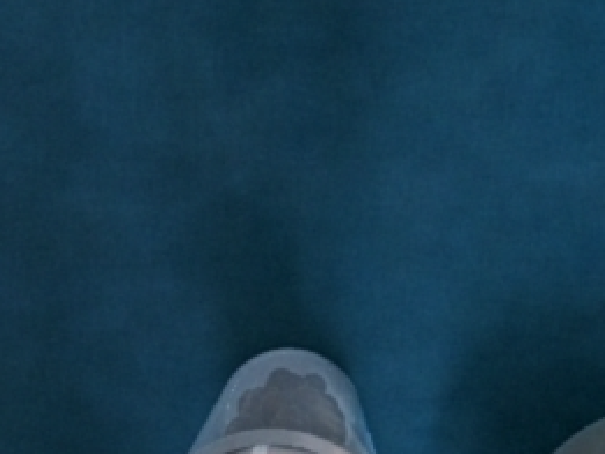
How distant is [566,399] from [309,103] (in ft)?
0.47

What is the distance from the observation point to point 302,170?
0.674 feet

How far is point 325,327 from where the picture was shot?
0.20 m

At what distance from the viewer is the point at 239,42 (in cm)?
20.6

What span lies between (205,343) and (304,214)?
6.0 cm

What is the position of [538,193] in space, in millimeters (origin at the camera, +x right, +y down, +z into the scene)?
(86, -12, 204)

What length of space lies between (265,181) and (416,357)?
85 mm

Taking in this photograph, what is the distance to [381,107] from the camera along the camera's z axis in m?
0.20

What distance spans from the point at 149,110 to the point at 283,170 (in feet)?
0.17

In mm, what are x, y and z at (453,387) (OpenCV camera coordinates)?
(56, 60, 204)

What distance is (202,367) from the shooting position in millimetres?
206

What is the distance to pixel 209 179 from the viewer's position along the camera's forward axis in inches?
8.11

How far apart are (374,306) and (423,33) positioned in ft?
0.33

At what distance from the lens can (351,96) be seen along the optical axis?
205 mm

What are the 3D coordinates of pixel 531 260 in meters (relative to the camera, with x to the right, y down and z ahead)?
(0.084, 0.013, 0.204)

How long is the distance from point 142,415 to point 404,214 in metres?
0.12

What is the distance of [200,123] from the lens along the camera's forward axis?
0.21m

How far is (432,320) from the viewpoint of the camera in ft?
0.67
